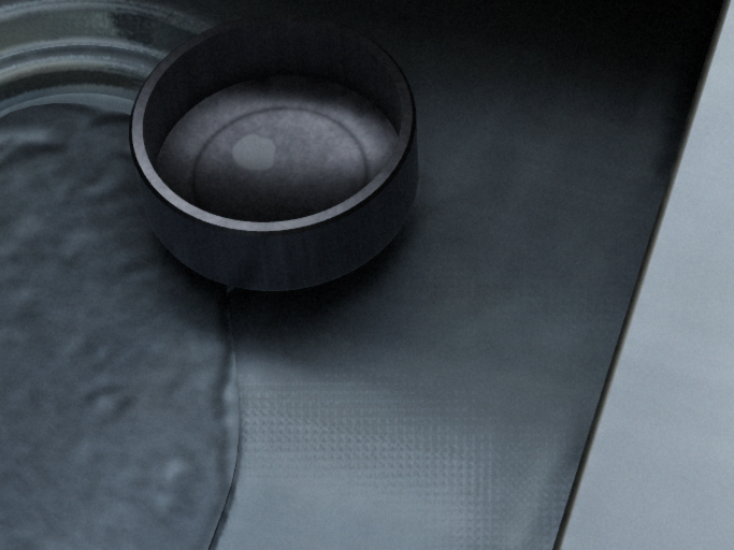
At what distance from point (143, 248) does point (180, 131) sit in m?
0.030

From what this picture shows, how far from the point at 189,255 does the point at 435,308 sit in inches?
2.17

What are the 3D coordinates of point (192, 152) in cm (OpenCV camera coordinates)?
(-4.0, -2.8, 45.5)

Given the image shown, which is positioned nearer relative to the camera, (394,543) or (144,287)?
(394,543)

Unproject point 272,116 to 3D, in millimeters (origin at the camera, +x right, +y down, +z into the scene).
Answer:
(-22, -37, 461)

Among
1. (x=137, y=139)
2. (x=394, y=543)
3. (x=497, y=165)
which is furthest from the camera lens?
(x=497, y=165)

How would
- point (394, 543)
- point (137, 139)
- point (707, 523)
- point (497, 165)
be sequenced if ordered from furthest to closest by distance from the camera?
point (497, 165) → point (137, 139) → point (394, 543) → point (707, 523)

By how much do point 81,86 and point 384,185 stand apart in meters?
0.108

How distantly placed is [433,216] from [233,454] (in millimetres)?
77

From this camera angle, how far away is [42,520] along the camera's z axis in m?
0.408

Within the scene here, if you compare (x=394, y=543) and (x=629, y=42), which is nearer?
(x=394, y=543)

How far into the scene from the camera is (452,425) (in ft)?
1.383

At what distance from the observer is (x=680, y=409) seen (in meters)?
0.207

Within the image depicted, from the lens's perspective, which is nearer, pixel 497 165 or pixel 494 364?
pixel 494 364

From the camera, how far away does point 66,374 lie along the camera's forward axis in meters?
0.429

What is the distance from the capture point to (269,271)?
42.7 centimetres

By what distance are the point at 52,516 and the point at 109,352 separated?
41 mm

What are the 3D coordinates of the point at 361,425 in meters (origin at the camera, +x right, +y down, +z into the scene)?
(-0.001, 0.032, 0.423)

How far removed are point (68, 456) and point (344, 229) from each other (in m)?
0.075

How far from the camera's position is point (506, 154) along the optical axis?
0.464m

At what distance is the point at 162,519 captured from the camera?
1.338ft

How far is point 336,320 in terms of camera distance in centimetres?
43.9

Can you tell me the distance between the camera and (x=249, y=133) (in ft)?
1.506
